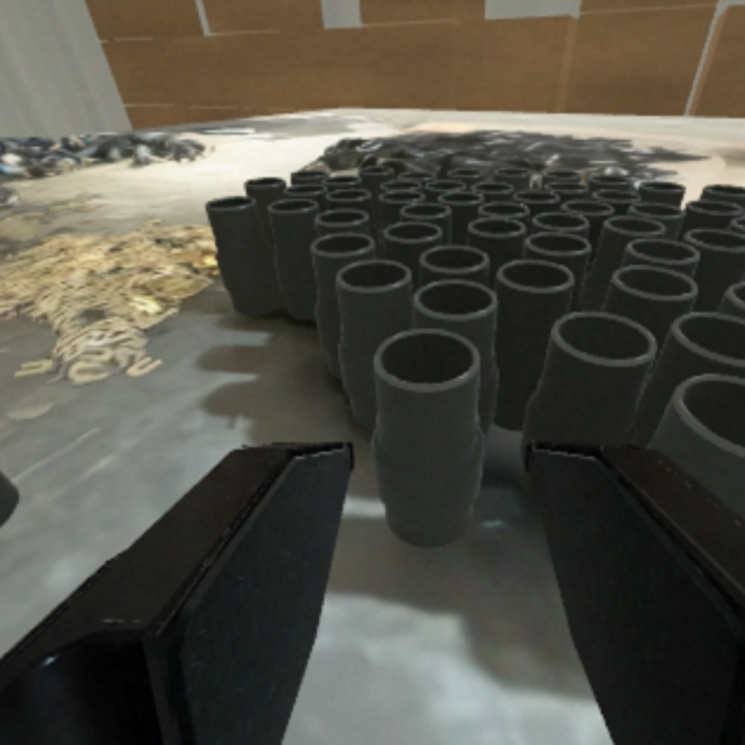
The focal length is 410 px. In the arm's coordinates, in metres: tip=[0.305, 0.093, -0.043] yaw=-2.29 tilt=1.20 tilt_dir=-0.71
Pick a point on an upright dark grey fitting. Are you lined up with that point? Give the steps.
Upright dark grey fitting: at (256, 275)
Where the gripper would land if lowered vertically: (439, 476)
Error right in the picture ~ -0.082 m
Error up in the picture ~ 0.122 m
Picture right, in the arm's axes = (cos(yaw), sin(yaw)) = (cos(-2.29), sin(-2.29)) = (-0.659, -0.752)
Picture up, in the arm's axes = (-sin(yaw), cos(yaw)) = (0.752, -0.659)
Move = error right * picture right + error up * picture up = -0.082 * (-0.659, -0.752) + 0.122 * (0.752, -0.659) = (0.146, -0.019) m
Target = tip + move = (0.305, 0.093) + (0.146, -0.019) = (0.451, 0.074) m
Distance to move = sqrt(0.146**2 + (-0.019)**2) = 0.147 m
Lined up (within 0.02 m)? 0.147 >= 0.02, so no
